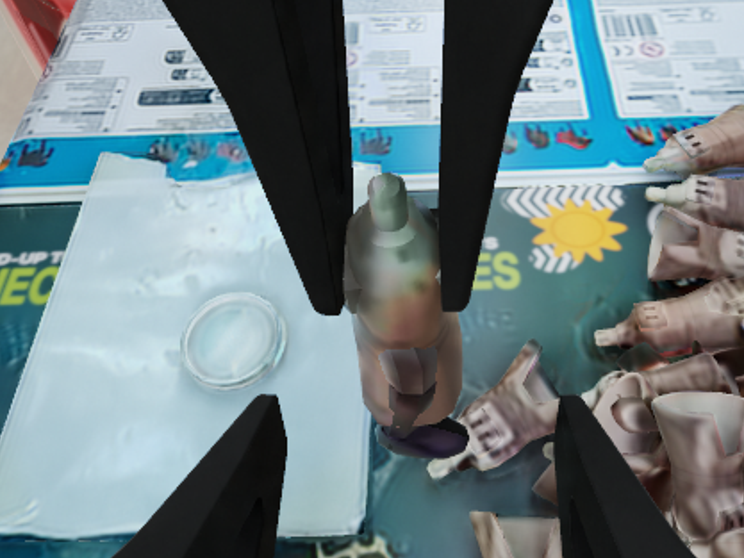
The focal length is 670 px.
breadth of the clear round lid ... 3.4cm
